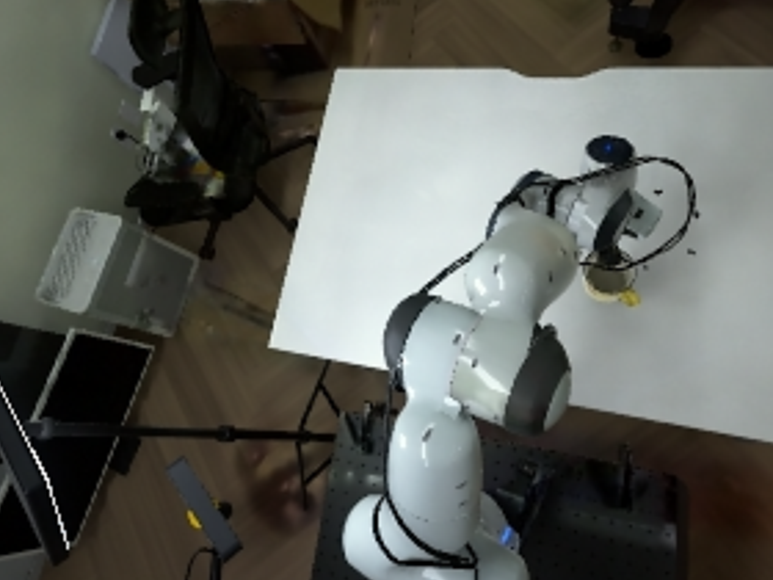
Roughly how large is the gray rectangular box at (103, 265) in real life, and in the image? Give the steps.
Real span ≈ 53.0 cm
Endpoints: (52, 251), (187, 290)
Span in the image = √((187 - 52)² + (290 - 251)²) = 141 px
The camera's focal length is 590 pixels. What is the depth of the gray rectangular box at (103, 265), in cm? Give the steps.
Distance = focal length · real span / span in the image = 590 · 53.0 / 141 = 221.8 cm
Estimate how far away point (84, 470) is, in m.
2.054
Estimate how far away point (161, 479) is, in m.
2.224
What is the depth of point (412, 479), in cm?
63.1
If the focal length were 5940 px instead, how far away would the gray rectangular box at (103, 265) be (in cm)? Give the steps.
Distance = focal length · real span / span in the image = 5940 · 53.0 / 141 = 2232.8 cm
